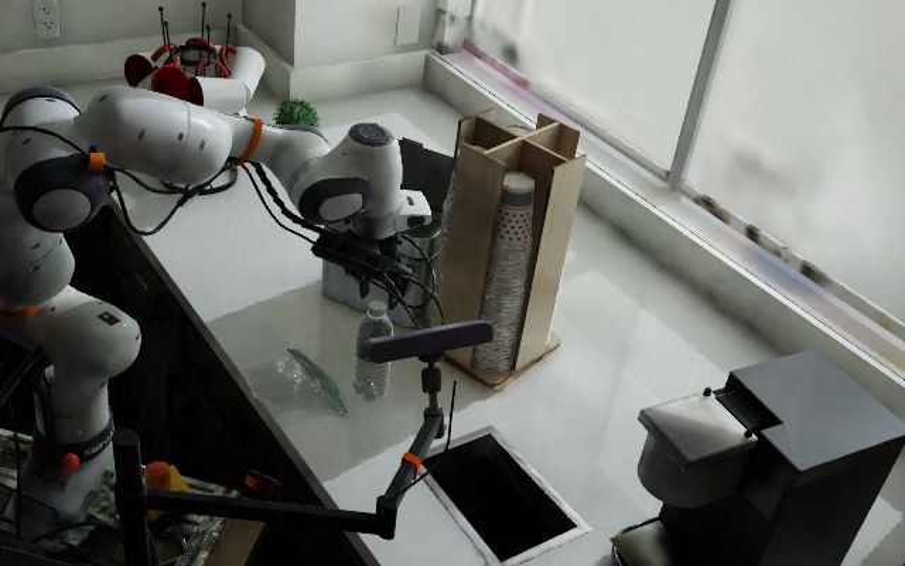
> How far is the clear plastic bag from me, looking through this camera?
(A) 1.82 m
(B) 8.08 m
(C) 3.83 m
A
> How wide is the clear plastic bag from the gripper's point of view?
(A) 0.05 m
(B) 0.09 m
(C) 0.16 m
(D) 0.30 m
C
